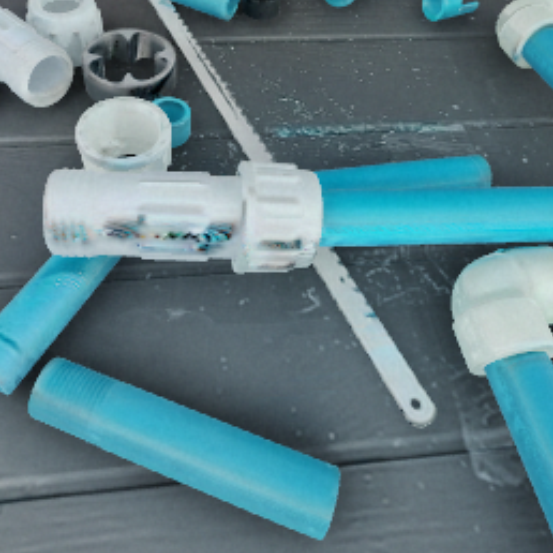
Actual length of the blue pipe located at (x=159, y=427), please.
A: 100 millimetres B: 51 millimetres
A

